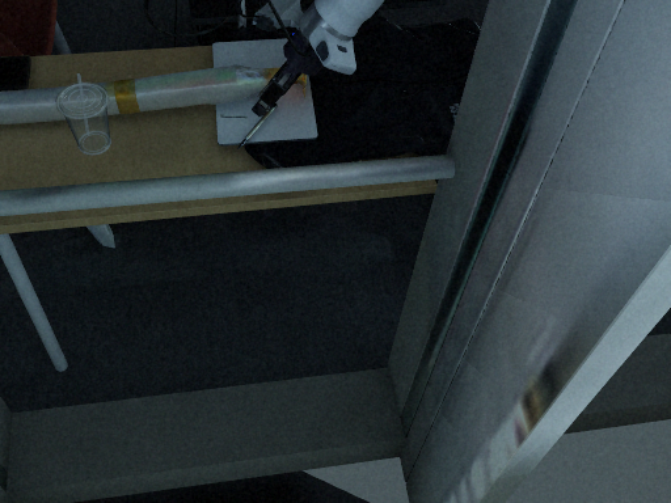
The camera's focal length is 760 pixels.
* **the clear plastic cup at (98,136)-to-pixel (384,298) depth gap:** 0.7 m
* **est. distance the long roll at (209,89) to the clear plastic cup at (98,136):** 0.2 m
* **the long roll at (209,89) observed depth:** 1.5 m
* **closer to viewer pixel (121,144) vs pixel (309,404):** pixel (121,144)
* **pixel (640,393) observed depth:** 2.0 m
